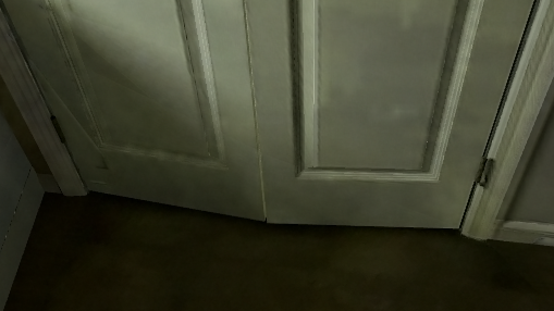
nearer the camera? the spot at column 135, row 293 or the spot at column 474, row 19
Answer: Looks like the spot at column 474, row 19.
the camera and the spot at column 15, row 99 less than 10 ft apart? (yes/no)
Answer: Yes.
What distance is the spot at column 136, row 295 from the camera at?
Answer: 5.9 ft from the camera.
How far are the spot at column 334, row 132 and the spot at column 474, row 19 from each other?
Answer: Straight line: 1.2 ft.
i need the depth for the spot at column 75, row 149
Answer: That's 5.8 ft.
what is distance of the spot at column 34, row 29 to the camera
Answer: The depth is 4.7 ft.
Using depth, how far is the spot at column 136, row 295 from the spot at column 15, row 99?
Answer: Just about 1.7 ft.
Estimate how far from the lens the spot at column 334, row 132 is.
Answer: I'd say 5.0 ft.
